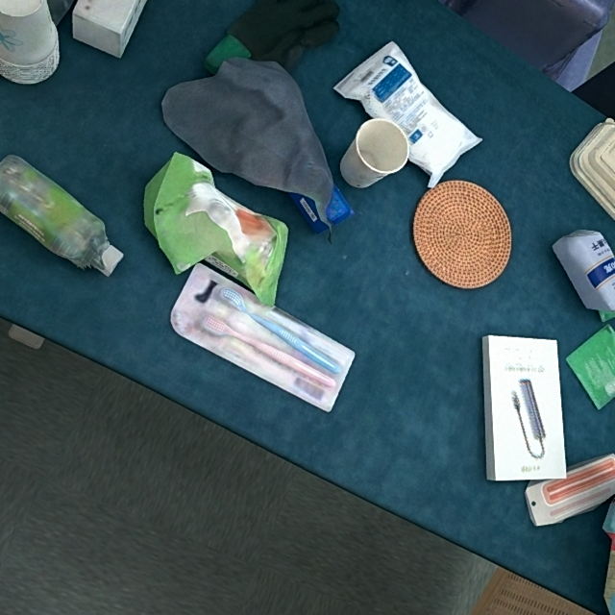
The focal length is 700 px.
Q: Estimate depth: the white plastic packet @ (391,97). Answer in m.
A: 0.950
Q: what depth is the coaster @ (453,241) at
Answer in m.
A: 0.976
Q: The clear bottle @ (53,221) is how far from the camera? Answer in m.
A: 0.767
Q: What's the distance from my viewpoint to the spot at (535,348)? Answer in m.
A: 0.975
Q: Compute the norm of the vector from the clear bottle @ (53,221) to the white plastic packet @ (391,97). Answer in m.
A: 0.475
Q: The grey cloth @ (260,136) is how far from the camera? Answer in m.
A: 0.859
